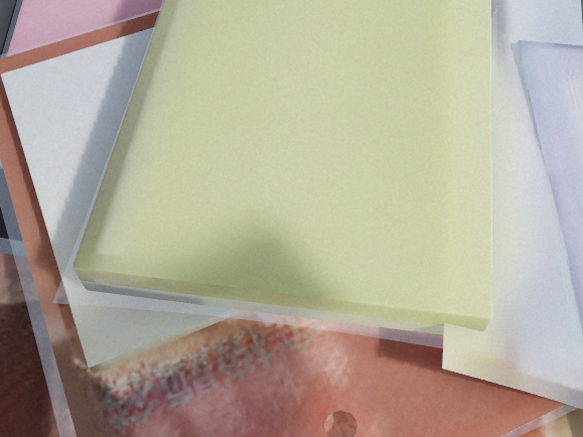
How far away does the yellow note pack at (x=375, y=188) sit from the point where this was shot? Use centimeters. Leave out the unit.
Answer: 13.8
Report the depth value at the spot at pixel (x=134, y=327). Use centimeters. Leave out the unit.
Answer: 13.5
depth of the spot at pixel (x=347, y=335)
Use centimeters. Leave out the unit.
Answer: 13.7
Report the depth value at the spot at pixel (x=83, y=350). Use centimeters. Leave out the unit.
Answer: 13.7
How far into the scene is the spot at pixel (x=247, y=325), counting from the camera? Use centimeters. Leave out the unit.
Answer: 13.9
